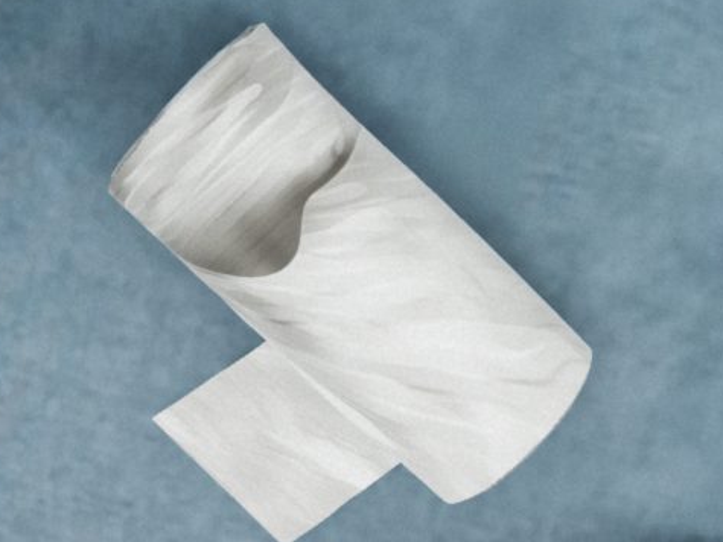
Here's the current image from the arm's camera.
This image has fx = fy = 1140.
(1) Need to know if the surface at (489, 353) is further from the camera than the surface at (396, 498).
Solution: No
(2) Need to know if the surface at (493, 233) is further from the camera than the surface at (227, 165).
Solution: Yes
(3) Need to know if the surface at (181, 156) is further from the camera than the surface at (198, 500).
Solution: No
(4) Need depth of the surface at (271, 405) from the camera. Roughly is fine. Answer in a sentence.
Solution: The scene depth at the surface at (271, 405) is 0.40 meters.
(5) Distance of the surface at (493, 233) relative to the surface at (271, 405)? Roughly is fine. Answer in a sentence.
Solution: The segment joining the surface at (271, 405) and the surface at (493, 233) has a length of 0.10 meters.
